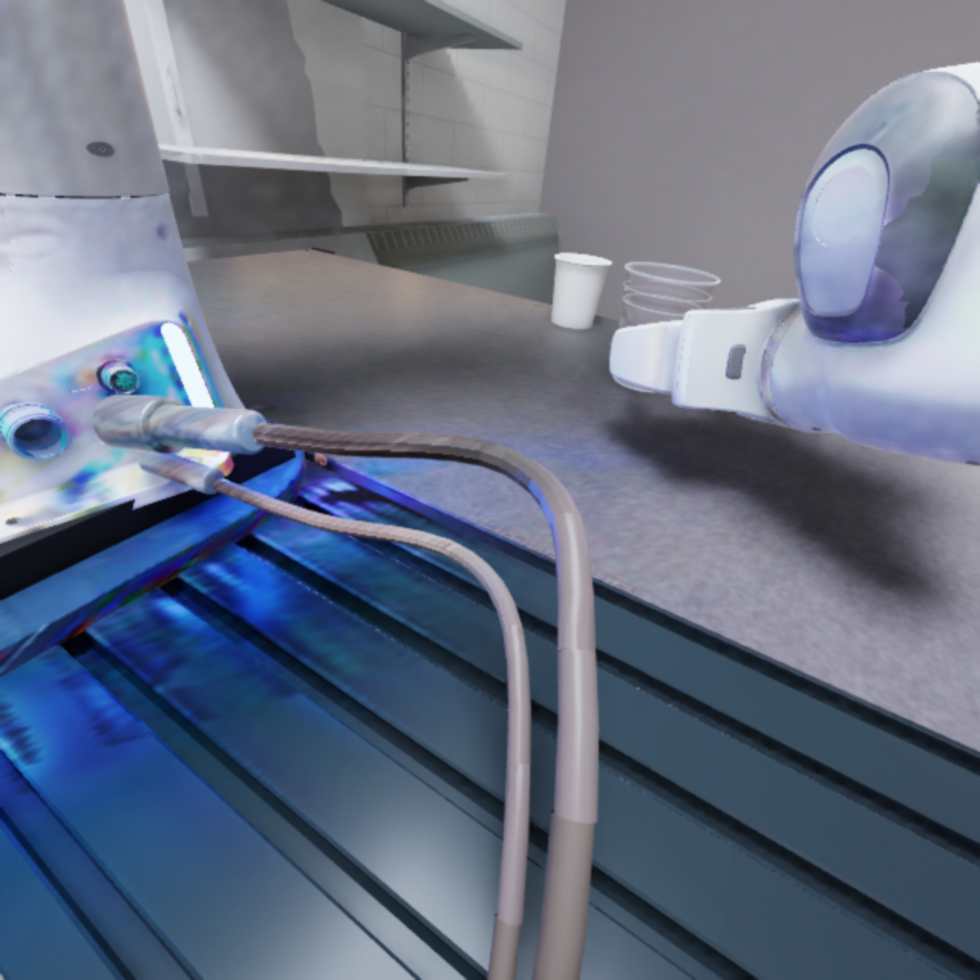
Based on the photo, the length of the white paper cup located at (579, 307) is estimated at 119 mm.
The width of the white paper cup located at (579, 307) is 69 mm.
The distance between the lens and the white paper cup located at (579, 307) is 718 mm.
